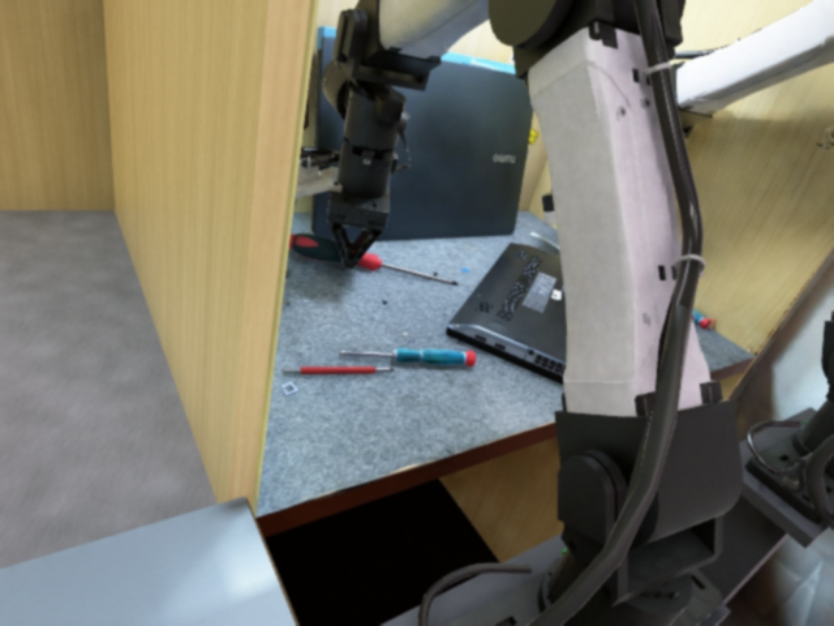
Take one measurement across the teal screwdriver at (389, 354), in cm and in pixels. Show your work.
Real span ≈ 13.4 cm
Opposite edges: (339, 353), (475, 358)
Span in pixels = √((475 − 339)² + (358 − 353)²) = 136 px
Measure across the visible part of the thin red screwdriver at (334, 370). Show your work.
Real span ≈ 10.1 cm
Opposite edges: (281, 370), (393, 370)
Span in pixels = 393 − 281 = 112 px
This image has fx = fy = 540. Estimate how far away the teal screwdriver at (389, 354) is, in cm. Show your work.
Depth = focal length × real span ÷ span in pixels = 540 × 13.4 ÷ 136 = 53.2 cm
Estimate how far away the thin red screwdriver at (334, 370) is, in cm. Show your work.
Depth = focal length × real span ÷ span in pixels = 540 × 10.1 ÷ 112 = 48.7 cm
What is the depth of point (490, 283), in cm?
67.1
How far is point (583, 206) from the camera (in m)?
0.283
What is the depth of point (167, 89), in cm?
33.0
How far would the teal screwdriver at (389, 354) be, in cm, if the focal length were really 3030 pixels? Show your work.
Depth = focal length × real span ÷ span in pixels = 3030 × 13.4 ÷ 136 = 298.5 cm
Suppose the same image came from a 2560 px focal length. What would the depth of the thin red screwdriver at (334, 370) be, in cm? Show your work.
Depth = focal length × real span ÷ span in pixels = 2560 × 10.1 ÷ 112 = 230.9 cm
